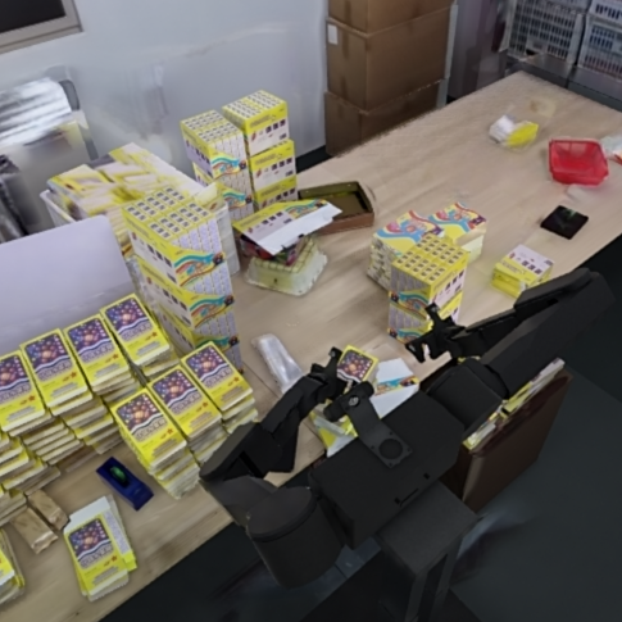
What is the depth value of the display box @ [187, 254]?
Answer:
5.0 feet.
What's the range from the camera to the surface at [80, 546]?
Answer:
5.1 feet.
Does the surface at [80, 275] or the surface at [217, 171] sit farther from the camera?
Answer:
The surface at [217, 171].
Need to know if the surface at [386, 529] is further from the camera than the surface at [390, 364]. (yes/no)
Answer:
No.
At what distance from the camera does the surface at [4, 420] appear?
Answer:
4.7 feet.
Quick one: depth of the surface at [109, 449]?
Answer:
5.7 feet.
Estimate how far the display box @ [187, 254] lies from the surface at [4, 420] in the physical scene.
Answer:
1.9 feet.
